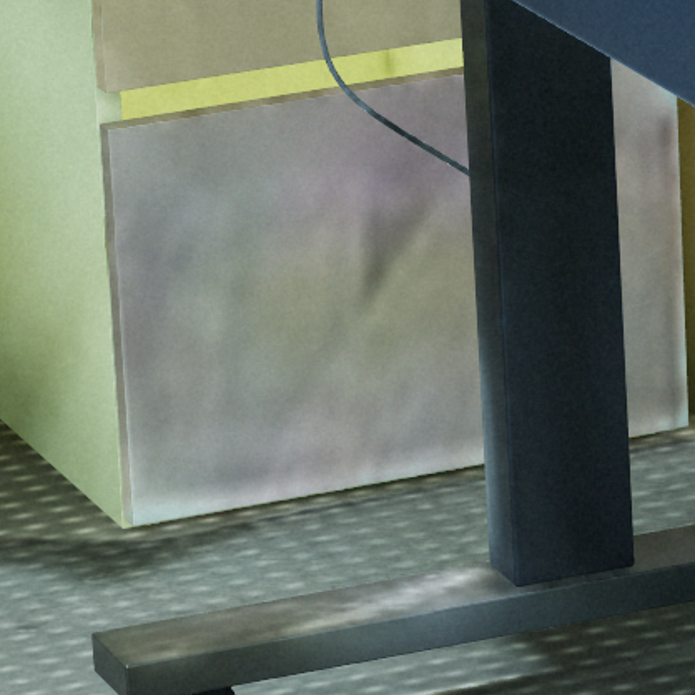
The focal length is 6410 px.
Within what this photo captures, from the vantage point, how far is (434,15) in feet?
14.236

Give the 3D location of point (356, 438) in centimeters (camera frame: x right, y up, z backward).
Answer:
(0.6, -6.2, -440.7)

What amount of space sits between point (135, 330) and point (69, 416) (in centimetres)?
15.5

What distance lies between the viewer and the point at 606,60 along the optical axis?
390.1cm

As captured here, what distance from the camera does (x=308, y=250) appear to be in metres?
4.353

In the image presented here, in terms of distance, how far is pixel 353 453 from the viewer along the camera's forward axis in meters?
4.409

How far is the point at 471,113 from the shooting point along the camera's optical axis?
3917 millimetres

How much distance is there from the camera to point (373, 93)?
4338mm

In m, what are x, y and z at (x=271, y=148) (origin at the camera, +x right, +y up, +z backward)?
(-0.051, 0.134, -4.322)

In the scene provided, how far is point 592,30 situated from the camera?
3.278 meters

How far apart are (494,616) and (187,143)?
490mm

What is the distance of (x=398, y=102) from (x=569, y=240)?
0.446 metres

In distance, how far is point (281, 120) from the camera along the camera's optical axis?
170.02 inches

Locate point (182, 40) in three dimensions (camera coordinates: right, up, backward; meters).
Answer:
(-0.110, 0.205, -4.275)

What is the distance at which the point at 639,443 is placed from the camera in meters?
4.497
